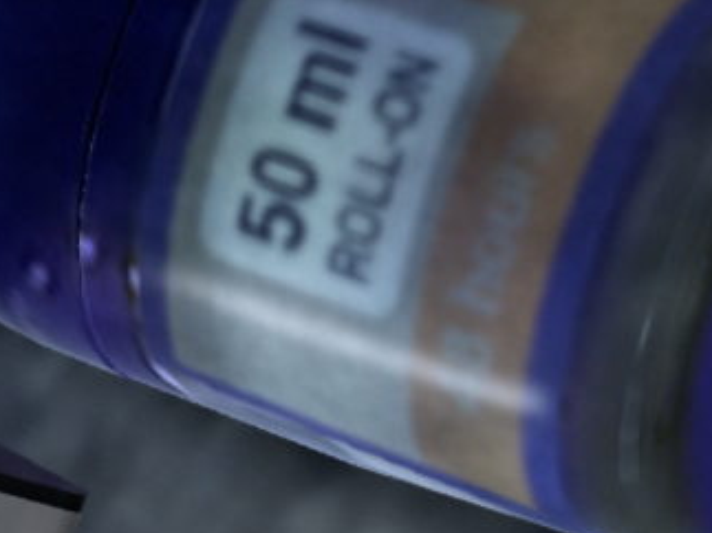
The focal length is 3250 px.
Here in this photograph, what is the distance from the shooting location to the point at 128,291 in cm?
29.7

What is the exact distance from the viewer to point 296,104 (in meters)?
0.283

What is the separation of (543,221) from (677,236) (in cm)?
1.2

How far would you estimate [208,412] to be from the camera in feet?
1.073

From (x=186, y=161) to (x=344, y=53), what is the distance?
1.9cm

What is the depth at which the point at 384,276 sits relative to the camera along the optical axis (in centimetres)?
27.7

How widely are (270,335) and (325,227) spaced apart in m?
0.012

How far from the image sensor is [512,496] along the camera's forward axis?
0.913ft

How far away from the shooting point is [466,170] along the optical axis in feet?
0.895

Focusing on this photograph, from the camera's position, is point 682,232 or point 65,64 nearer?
point 682,232

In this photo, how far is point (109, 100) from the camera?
29.5cm

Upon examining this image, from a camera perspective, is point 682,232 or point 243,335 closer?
point 682,232

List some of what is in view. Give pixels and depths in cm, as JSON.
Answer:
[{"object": "dark blue cylindrical container", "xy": [406, 146], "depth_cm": 27.6}]

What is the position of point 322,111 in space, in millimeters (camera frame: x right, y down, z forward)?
(-3, -13, 281)

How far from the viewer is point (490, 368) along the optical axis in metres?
0.272

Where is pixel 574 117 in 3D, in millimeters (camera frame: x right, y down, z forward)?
(18, -12, 269)

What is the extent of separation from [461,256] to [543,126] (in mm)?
13
